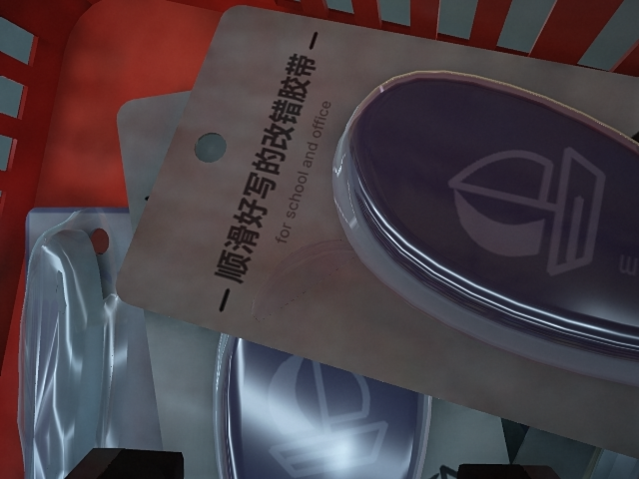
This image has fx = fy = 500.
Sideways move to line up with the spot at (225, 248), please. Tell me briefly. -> The TCP must translate sideways to align with the spot at (225, 248), by 1.9 cm left.
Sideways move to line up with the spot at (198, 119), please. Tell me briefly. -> The TCP must translate sideways to align with the spot at (198, 119), by 2.7 cm left.
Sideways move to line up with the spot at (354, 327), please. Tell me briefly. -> The TCP must translate sideways to align with the spot at (354, 327), by 0.7 cm right.
